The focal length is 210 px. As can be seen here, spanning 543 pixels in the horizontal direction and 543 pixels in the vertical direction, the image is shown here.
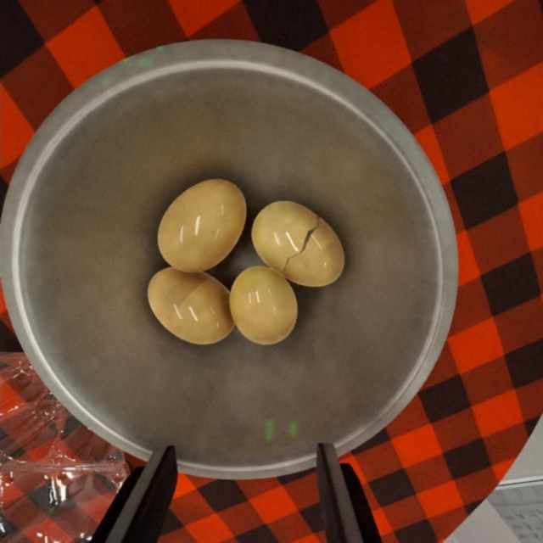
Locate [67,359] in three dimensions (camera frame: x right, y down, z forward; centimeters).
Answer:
(-10.0, 4.3, 10.2)

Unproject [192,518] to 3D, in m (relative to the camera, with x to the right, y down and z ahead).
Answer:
(-0.085, 0.266, 0.225)

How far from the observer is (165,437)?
11.5 centimetres

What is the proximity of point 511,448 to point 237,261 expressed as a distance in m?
0.322

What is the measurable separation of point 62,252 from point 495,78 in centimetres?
27.4

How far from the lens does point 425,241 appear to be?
88 millimetres

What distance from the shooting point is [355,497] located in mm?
70

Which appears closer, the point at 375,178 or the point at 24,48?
the point at 375,178

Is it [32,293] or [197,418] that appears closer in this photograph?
[32,293]

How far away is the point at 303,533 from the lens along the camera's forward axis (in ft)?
0.756

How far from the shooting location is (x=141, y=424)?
0.113 metres

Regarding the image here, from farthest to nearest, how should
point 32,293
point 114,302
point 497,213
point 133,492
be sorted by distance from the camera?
1. point 497,213
2. point 114,302
3. point 32,293
4. point 133,492

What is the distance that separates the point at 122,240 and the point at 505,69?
0.871 ft

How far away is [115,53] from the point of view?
0.435 ft

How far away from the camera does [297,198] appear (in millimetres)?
136

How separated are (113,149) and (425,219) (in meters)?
0.133

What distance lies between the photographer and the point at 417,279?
9.7 centimetres
